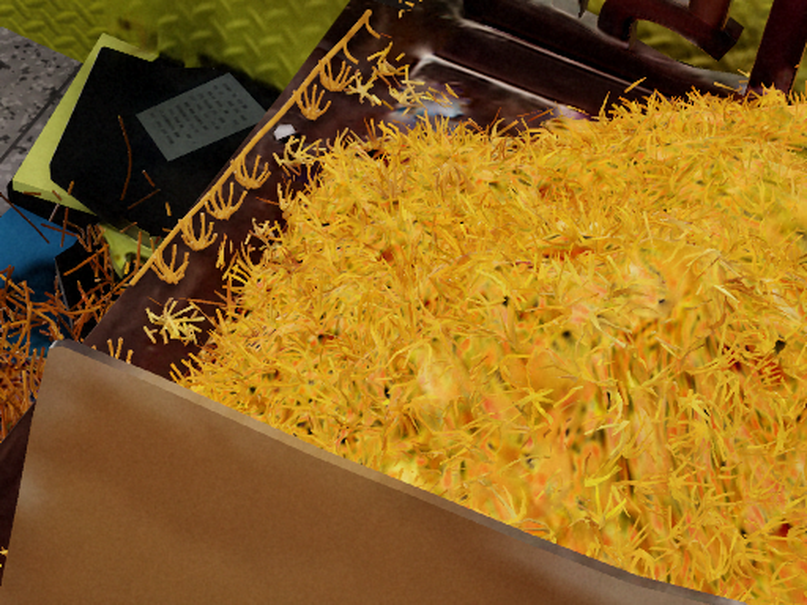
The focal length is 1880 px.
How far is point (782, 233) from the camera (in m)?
1.03
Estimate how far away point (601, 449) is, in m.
0.89
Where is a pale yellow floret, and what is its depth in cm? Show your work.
Pixel: (167, 320)
Opposite edges: (160, 329), (196, 312)
Span in pixels = √((196 − 160)² + (329 − 312)²) = 40 px
Physical span ≈ 2.3 cm
Depth = focal length × physical span / span in pixels = 1880 × 2.3 / 40 = 108.1 cm
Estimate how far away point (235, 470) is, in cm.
61.9
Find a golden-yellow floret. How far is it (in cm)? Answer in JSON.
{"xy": [248, 180], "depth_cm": 117.5}
